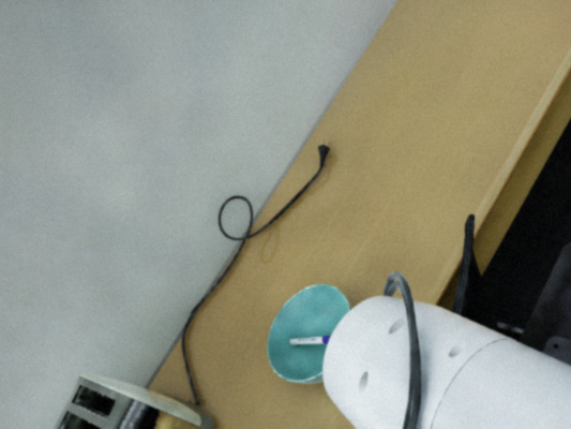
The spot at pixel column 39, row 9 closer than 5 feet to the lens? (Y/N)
Y
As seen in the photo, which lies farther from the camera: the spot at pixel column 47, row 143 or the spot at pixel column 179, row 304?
the spot at pixel column 179, row 304
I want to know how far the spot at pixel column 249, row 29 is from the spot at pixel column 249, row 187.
1.1 feet
